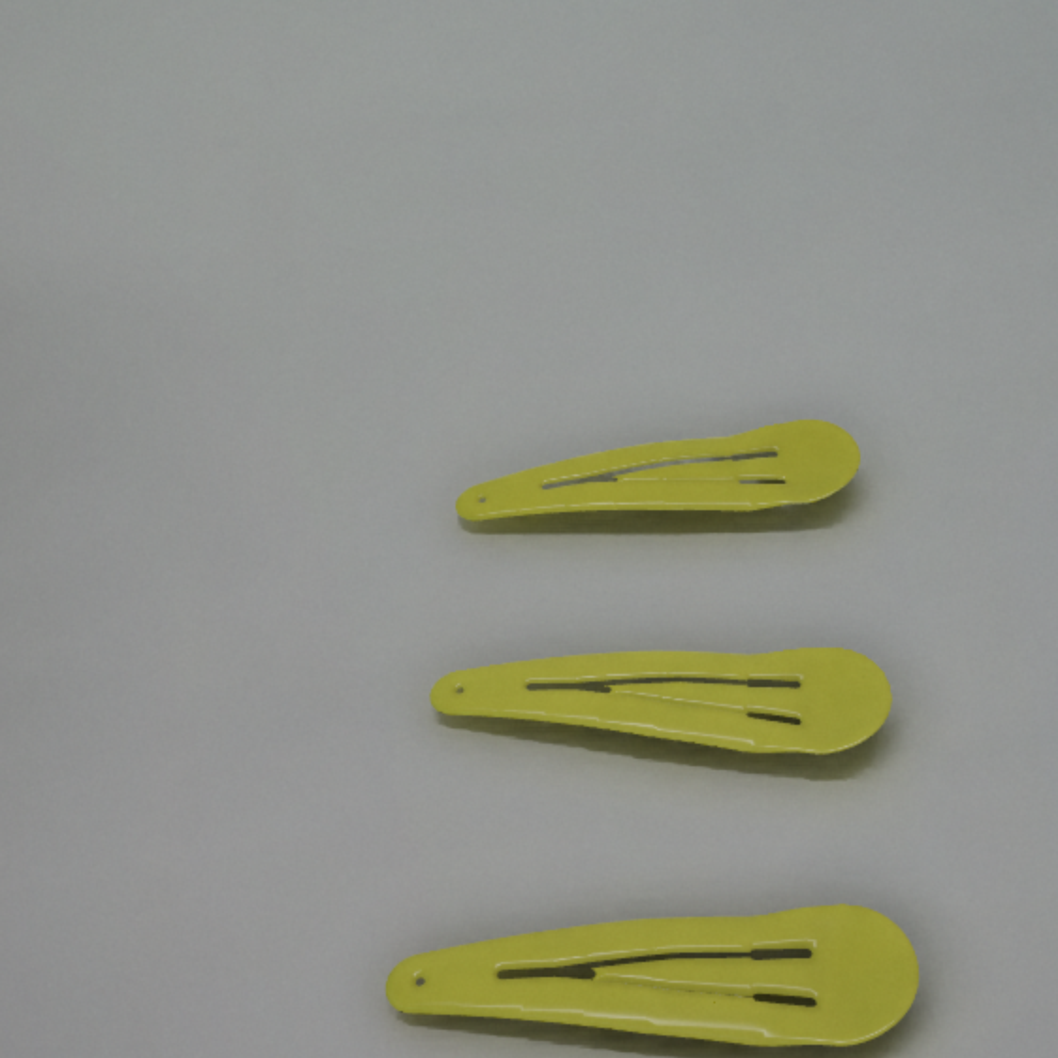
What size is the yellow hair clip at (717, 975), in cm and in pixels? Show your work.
Actual size: about 4.5 cm
Endpoints: (389, 975), (918, 975)
Size in pixels = 918 - 389 = 529 px
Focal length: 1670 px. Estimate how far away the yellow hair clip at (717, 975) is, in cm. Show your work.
Distance from the camera = focal length * actual size / size in pixels = 1670 * 4.5 / 529 = 14.2 cm
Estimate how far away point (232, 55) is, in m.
0.26
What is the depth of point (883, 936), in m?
0.14
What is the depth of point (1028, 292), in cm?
21.6
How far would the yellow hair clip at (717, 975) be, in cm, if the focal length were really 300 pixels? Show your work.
Distance from the camera = focal length * actual size / size in pixels = 300 * 4.5 / 529 = 2.6 cm
